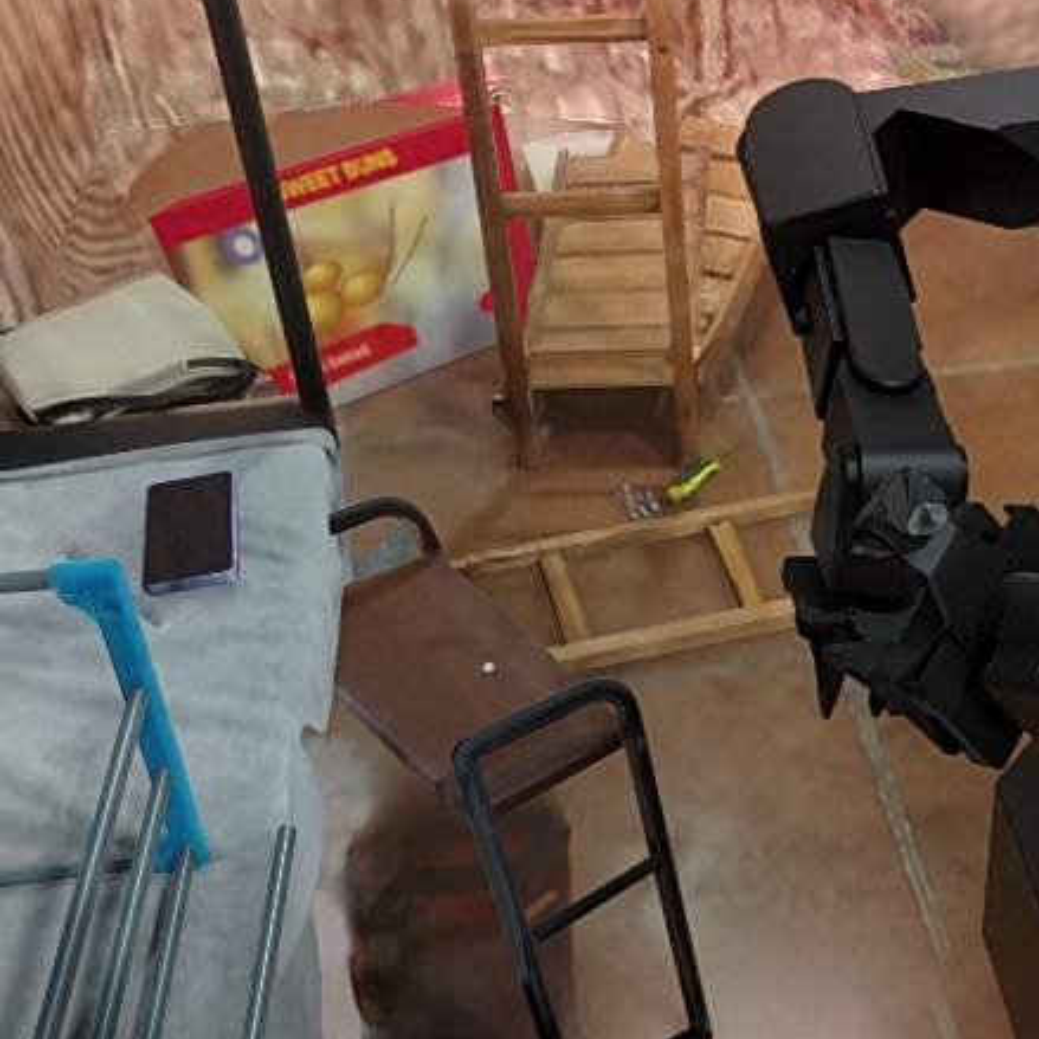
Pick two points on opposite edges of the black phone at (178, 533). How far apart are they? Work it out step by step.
Physical span ≈ 8.2 cm
Edge pixels: (144, 533), (239, 533)
Span in the image = 239 - 144 = 95 px
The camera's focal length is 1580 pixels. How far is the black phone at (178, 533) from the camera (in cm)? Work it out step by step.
Depth = focal length · physical span / span in the image = 1580 · 8.2 / 95 = 136.4 cm
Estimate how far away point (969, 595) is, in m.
0.662
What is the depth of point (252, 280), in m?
2.215
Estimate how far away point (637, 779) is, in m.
1.308
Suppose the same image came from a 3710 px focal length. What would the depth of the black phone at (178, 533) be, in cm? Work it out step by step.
Depth = focal length · physical span / span in the image = 3710 · 8.2 / 95 = 320.2 cm
